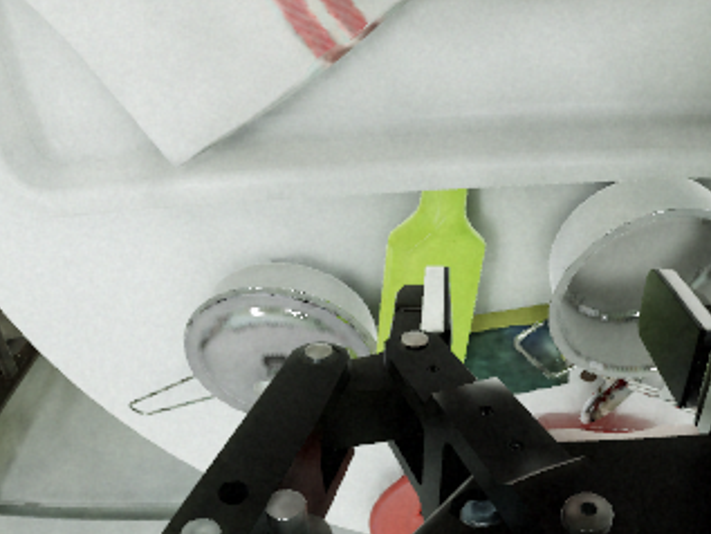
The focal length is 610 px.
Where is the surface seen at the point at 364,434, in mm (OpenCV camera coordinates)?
(1, 33, 117)

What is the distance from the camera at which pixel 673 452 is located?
0.283 feet

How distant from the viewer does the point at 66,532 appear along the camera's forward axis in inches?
36.39

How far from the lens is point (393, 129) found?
229 millimetres

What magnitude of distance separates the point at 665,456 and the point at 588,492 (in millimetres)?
26

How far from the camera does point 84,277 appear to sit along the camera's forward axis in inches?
12.29

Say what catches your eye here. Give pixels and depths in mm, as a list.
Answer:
- steel pan (351, 310): 281 mm

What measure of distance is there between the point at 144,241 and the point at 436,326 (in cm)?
20.6

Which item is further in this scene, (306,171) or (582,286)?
(582,286)

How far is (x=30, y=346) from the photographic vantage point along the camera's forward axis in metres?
1.19

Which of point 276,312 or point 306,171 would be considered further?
point 276,312

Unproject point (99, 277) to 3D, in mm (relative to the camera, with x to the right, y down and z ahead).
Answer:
(-139, 7, 311)

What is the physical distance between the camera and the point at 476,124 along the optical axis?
22.4 centimetres

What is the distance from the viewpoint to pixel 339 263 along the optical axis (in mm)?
289

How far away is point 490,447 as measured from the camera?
8.3cm

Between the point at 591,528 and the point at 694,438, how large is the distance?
0.127 ft

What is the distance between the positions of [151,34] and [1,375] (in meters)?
1.14
